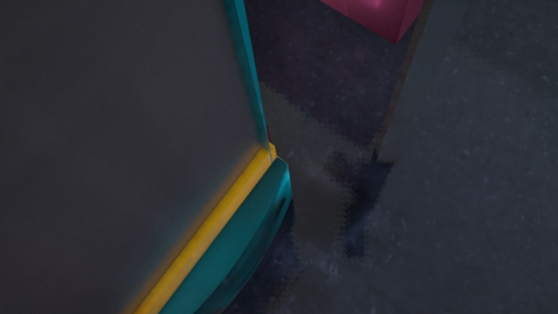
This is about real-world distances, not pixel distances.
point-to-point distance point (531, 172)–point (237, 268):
0.707 m
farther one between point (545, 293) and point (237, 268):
point (545, 293)
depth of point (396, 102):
0.939 m
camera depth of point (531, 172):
1.226 m
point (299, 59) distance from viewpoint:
1.350 m
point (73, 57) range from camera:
0.399 m
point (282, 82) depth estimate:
1.333 m
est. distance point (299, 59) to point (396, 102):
0.462 m
